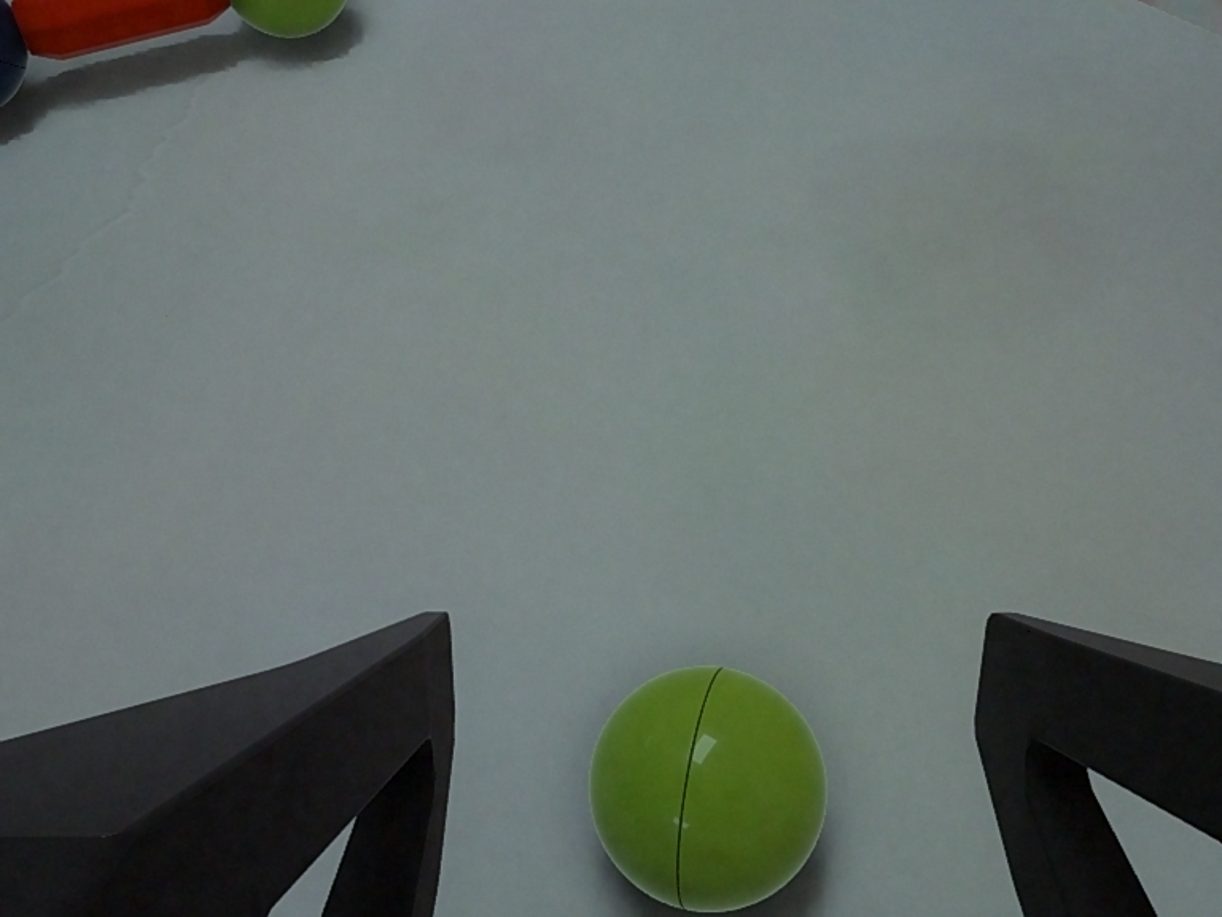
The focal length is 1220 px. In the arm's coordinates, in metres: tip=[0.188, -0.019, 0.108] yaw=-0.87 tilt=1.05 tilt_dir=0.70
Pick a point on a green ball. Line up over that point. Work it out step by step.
Green ball: at (710, 822)
Spot straight below the gripper: (690, 852)
Offset right in the picture: about 0.002 m
Offset up in the picture: about 0.002 m
Picture right, in the arm's axes = (cos(yaw), sin(yaw)) = (cos(-0.87), sin(-0.87)) = (0.645, -0.764)
Picture up, in the arm's axes = (-sin(yaw), cos(yaw)) = (0.764, 0.645)
Move = offset right * picture right + offset up * picture up = 0.002 * (0.645, -0.764) + 0.002 * (0.764, 0.645) = (0.003, 0.000) m
Goal = tip + move = (0.188, -0.019) + (0.003, 0.000) = (0.191, -0.019) m
Distance to move = sqrt(0.003^2 + 0.000^2) = 0.003 m
Lined up to begin with (within 0.02 m)? 0.003 < 0.02, so yes
